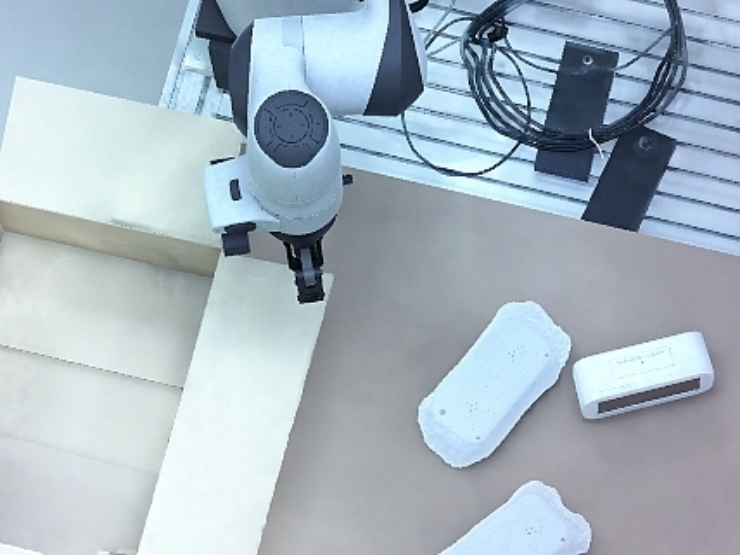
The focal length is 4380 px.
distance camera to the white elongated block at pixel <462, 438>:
4.48 m
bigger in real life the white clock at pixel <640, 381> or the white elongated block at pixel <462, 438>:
the white elongated block
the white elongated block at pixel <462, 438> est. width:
0.09 m
